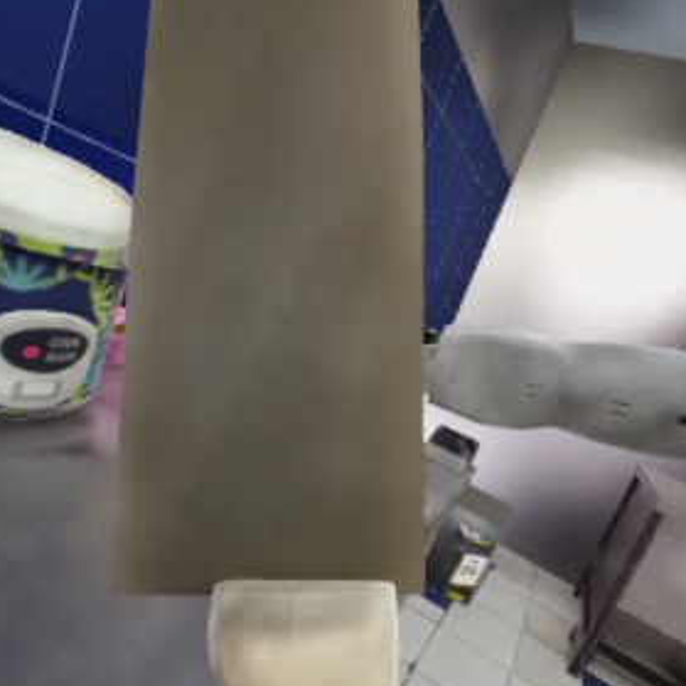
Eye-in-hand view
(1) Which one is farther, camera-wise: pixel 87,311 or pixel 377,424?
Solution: Pixel 87,311.
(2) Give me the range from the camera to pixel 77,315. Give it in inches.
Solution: Maybe 21.2 inches.
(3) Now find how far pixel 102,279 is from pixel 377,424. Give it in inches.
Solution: About 21.1 inches, straight-line.
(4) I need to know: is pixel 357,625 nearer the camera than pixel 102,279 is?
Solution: yes
